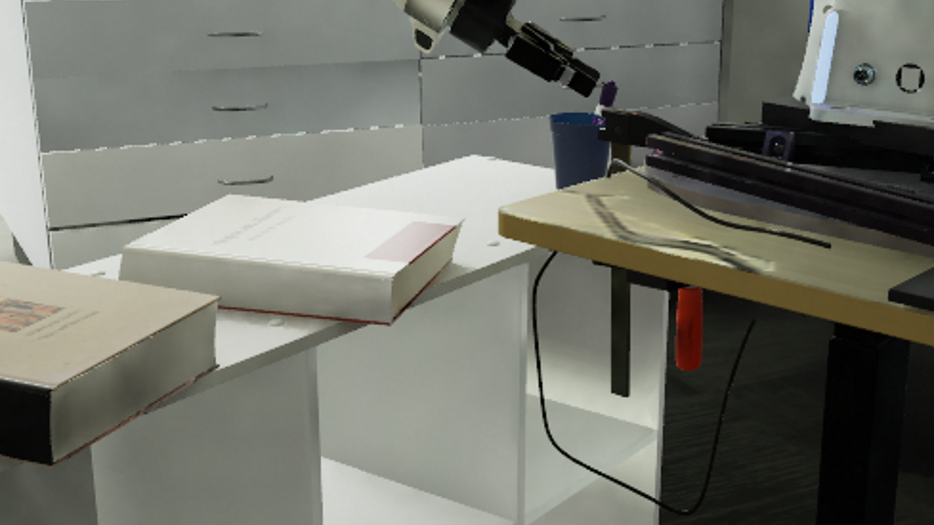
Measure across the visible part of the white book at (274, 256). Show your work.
Physical size: about 26.5 cm
Edges: (133, 242), (439, 273)
Size in pixels = sqrt((439 - 133)^2 + (273 - 242)^2) = 308 px
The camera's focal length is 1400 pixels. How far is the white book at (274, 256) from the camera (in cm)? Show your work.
Depth = focal length * physical size / size in pixels = 1400 * 26.5 / 308 = 120.5 cm
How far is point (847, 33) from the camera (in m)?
1.133
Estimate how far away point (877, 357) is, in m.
1.399
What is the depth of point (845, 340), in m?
1.417
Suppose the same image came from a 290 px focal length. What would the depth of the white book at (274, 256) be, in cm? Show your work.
Depth = focal length * physical size / size in pixels = 290 * 26.5 / 308 = 25.0 cm
